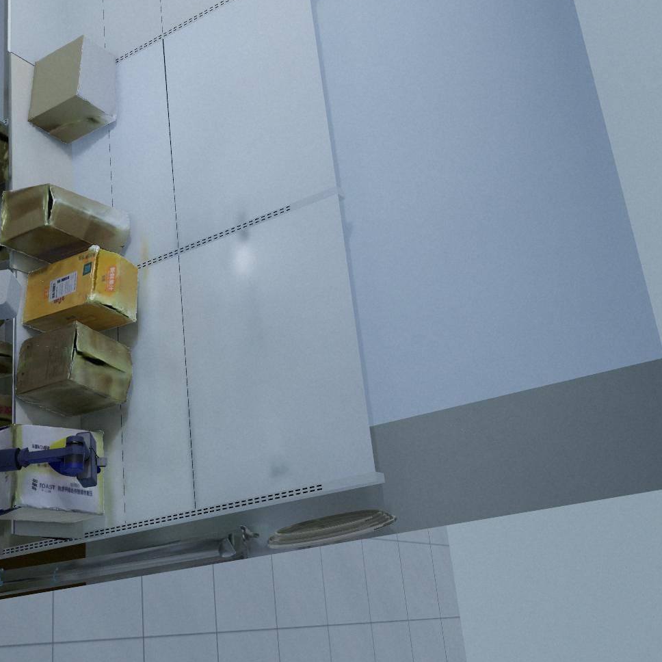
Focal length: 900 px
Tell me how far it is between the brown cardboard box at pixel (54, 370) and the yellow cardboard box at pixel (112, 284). 0.34 m
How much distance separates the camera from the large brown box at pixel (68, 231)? 3.01 m
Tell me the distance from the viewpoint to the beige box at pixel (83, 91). 3.25 m
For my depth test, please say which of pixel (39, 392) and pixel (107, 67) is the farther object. Pixel (107, 67)
